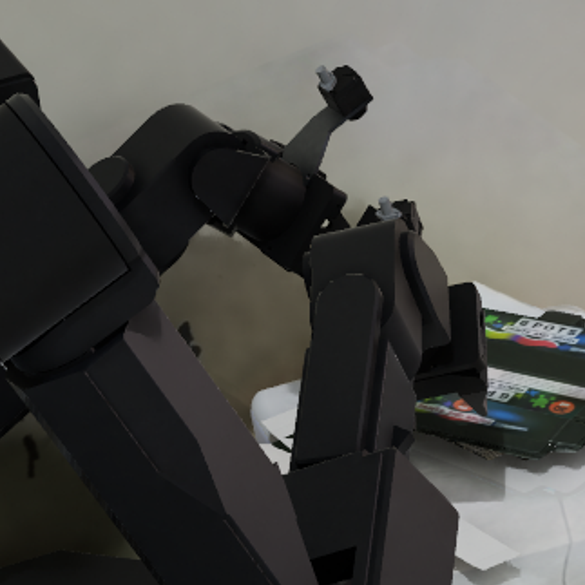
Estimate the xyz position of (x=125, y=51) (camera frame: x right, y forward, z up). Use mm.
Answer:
(-116, 3591, 168)

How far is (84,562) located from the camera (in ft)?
11.952

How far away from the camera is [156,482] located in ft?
9.856

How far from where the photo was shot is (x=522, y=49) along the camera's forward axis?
3.717 m

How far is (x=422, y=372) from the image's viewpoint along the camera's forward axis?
3377 millimetres

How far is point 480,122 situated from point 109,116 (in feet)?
0.955

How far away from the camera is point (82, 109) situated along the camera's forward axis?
3596 millimetres

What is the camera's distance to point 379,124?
369.5cm

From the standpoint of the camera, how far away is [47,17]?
3.557 m

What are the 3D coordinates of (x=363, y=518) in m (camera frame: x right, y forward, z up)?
(0.043, 3.130, -0.138)

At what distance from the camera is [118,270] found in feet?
9.698

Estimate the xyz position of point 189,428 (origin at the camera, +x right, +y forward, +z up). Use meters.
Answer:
(-0.060, 3.001, -0.079)

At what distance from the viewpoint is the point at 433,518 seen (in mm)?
3176
